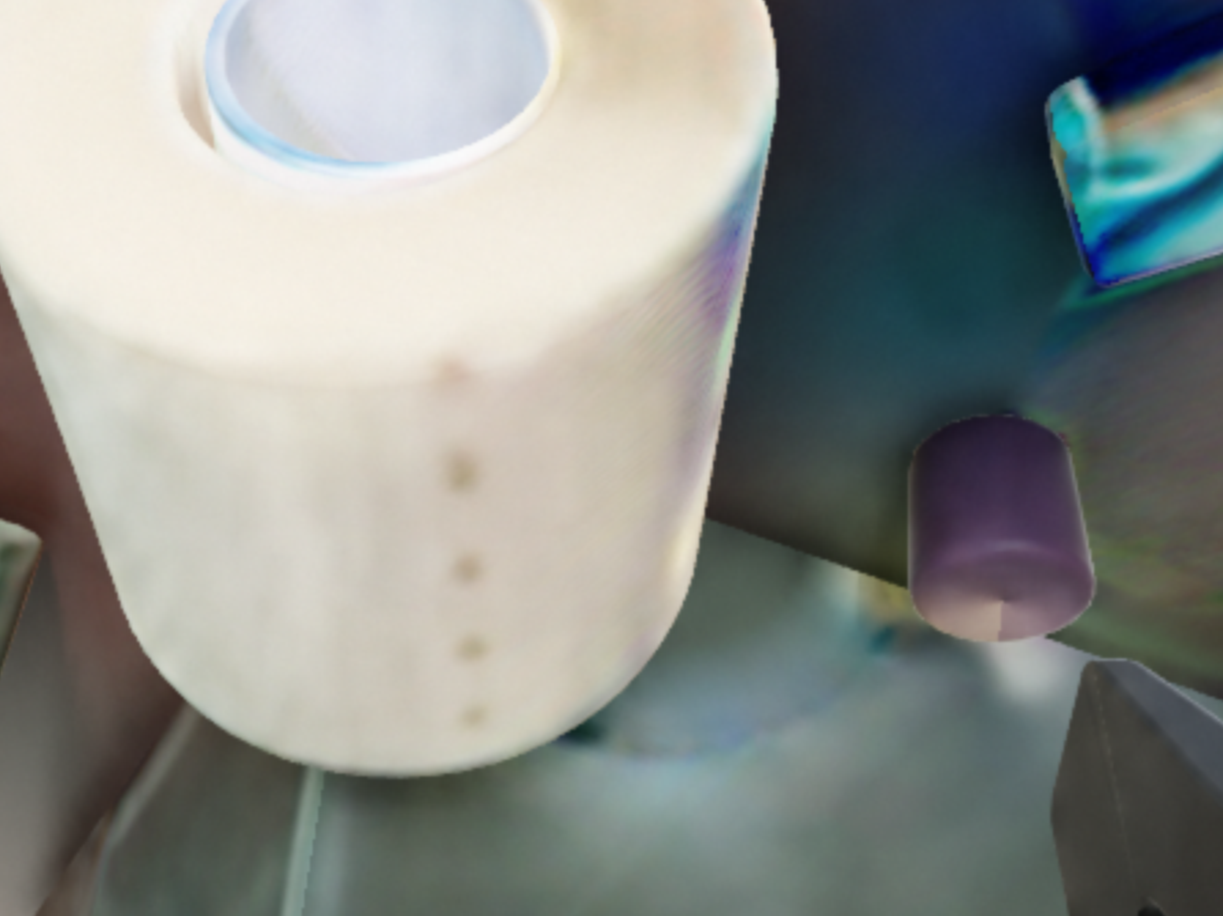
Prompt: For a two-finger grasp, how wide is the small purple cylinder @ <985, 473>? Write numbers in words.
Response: Nineteen millimetres

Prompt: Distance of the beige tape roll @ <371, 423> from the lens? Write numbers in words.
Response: One hundred thirteen millimetres

